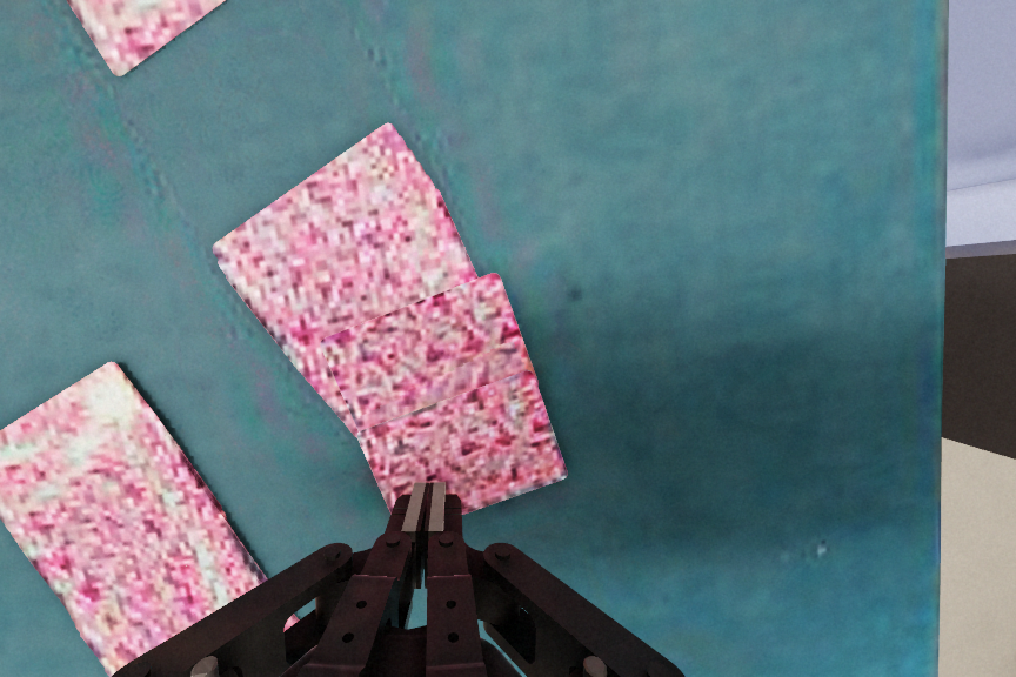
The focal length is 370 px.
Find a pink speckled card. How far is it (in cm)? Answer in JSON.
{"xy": [483, 461], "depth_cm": 17.6}
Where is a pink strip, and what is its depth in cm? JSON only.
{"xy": [307, 242], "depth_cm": 16.3}
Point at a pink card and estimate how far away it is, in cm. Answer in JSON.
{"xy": [104, 483], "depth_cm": 17.5}
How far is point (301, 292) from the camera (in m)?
0.166
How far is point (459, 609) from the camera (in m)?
0.091
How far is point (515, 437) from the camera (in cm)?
17.4
